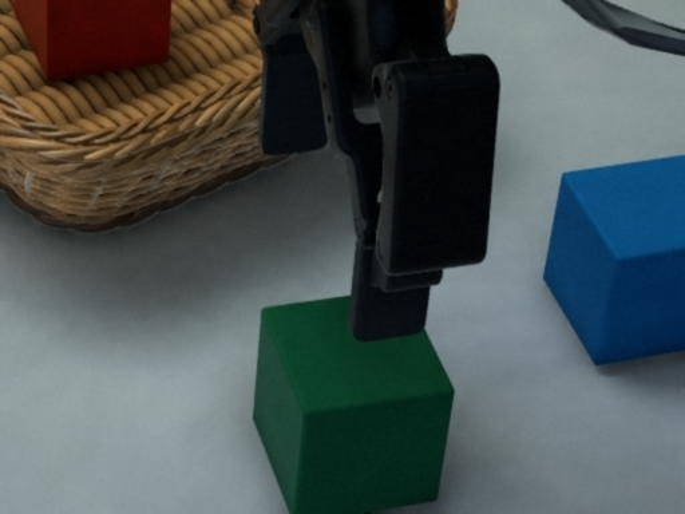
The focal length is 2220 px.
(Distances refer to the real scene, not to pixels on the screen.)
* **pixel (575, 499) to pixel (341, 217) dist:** 158 mm
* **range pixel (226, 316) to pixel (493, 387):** 96 mm
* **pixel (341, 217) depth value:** 821 mm
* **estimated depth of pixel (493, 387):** 757 mm
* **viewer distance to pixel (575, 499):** 719 mm
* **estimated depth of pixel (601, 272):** 750 mm
